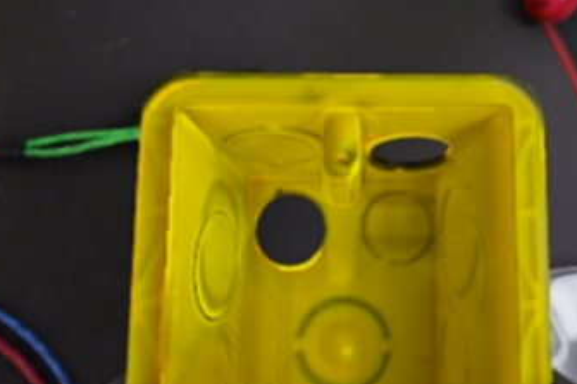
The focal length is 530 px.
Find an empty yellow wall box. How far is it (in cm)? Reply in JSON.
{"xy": [236, 374], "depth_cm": 13.1}
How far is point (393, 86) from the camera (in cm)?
9.9
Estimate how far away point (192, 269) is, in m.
0.107
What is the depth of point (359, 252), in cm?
13.7
